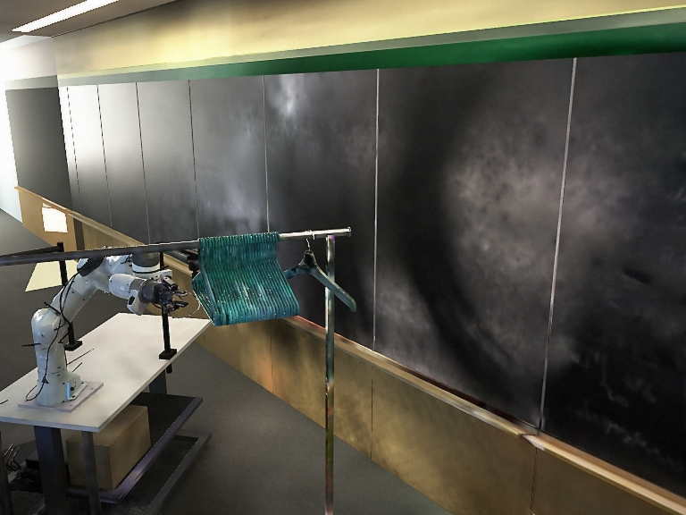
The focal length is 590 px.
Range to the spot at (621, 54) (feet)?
About 6.6 ft
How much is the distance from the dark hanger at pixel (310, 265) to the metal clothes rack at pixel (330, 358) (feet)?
About 1.2 ft
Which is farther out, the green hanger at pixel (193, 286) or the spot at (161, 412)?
The spot at (161, 412)
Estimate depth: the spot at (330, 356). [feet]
About 7.0 ft
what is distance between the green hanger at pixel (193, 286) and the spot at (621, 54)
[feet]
About 5.5 ft
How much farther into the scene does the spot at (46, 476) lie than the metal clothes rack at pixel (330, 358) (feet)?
About 1.5 ft
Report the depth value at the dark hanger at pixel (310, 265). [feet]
About 6.6 ft
